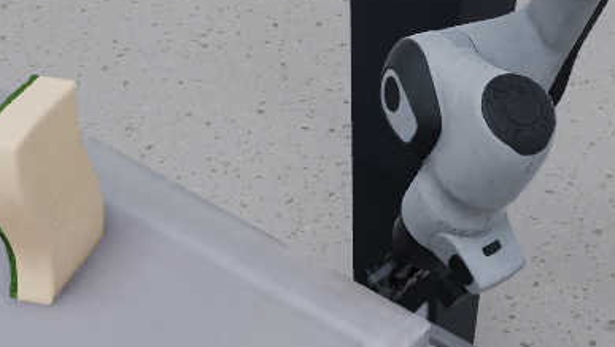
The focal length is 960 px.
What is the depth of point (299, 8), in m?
2.485
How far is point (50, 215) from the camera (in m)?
0.534
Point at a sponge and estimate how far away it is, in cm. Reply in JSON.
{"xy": [15, 171], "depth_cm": 49.4}
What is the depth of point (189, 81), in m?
2.284
